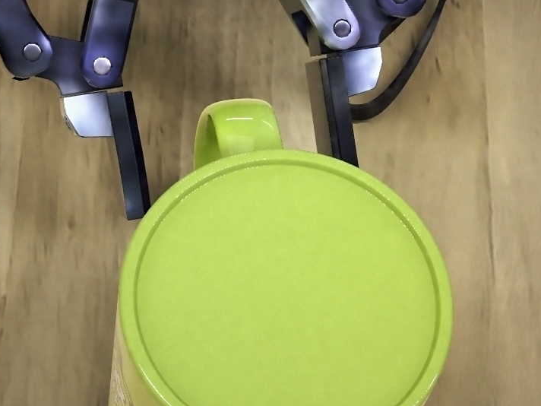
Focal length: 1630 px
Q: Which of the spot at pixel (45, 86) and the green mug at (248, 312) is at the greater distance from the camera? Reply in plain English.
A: The spot at pixel (45, 86) lies farther out.
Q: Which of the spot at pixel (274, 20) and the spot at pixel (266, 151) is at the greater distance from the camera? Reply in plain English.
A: The spot at pixel (274, 20) lies farther out.
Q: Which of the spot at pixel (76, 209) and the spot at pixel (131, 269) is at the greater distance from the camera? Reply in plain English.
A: The spot at pixel (76, 209) lies farther out.
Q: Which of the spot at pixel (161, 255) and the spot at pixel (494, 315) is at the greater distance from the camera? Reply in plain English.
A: The spot at pixel (494, 315) lies farther out.
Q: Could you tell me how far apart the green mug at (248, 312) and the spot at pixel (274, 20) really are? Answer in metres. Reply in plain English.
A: Looks like 0.175 meters.
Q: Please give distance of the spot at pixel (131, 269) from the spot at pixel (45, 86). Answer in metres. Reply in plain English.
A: Looks like 0.146 meters.
